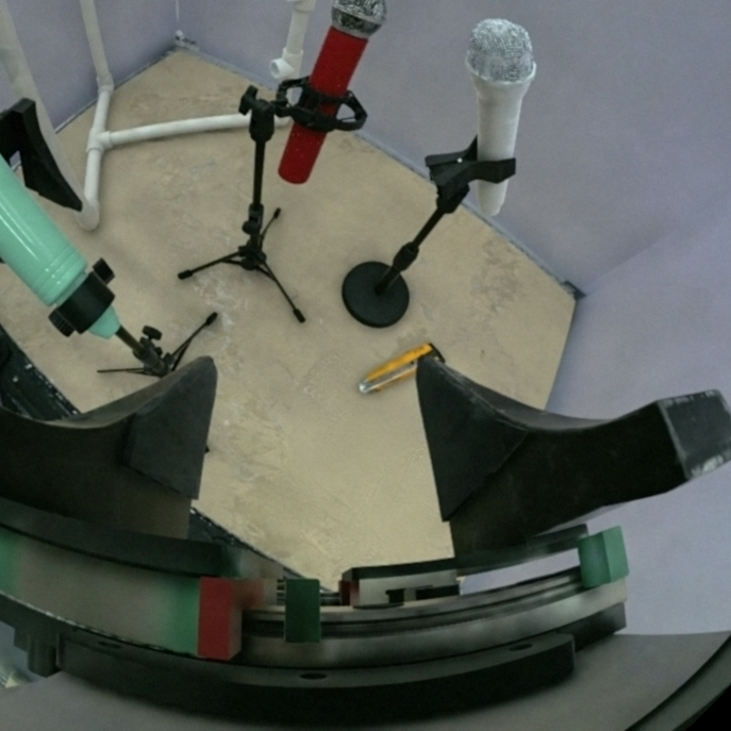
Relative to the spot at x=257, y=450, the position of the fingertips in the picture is higher.
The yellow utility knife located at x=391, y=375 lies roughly 417 millimetres from the fingertips.
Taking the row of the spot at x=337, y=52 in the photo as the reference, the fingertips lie below it.
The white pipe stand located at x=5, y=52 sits 417 millimetres from the gripper's fingertips.
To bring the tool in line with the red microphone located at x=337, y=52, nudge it right.
